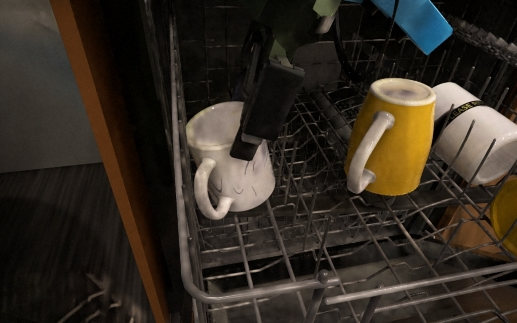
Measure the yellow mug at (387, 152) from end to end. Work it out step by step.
Real size ≈ 12.7 cm
Opposite edges: (379, 194), (403, 78)
Size in pixels = √((403 - 379)² + (194 - 78)²) = 118 px
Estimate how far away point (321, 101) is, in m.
0.614
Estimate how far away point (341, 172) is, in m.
1.106
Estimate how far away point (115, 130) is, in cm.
49.3
